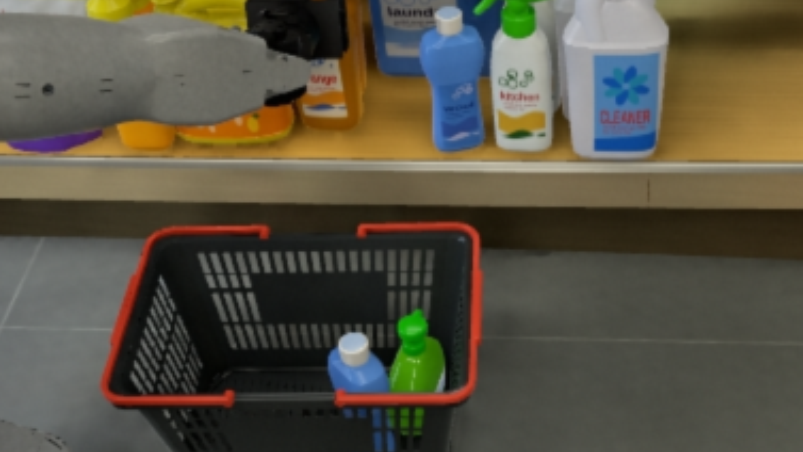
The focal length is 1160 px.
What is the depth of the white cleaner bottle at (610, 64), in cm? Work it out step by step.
Actual size ≈ 10.8 cm
Endpoints: (566, 60), (664, 70)
Size in the image = √((664 - 566)² + (70 - 60)²) = 99 px
Depth = focal length · actual size / size in the image = 1160 · 10.8 / 99 = 126.5 cm
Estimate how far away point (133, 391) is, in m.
1.169
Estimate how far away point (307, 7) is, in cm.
125.1
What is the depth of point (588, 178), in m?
1.381
